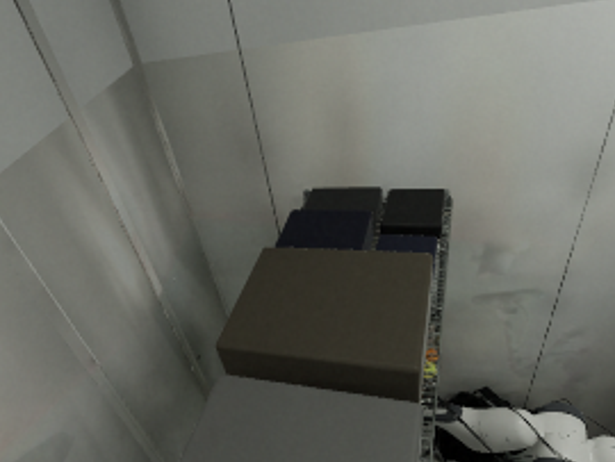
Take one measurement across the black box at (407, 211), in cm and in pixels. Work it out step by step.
Physical size ≈ 18.7 cm
Edges: (384, 209), (443, 214)
Size in the image = sqrt((443 - 384)^2 + (214 - 209)^2) = 59 px
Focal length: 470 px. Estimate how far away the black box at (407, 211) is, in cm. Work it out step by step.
Depth = focal length * physical size / size in the image = 470 * 18.7 / 59 = 149.0 cm
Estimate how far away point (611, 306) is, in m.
1.853
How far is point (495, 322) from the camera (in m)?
2.067
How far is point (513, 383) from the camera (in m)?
2.309
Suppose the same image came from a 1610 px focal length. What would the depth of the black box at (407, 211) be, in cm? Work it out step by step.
Depth = focal length * physical size / size in the image = 1610 * 18.7 / 59 = 510.3 cm
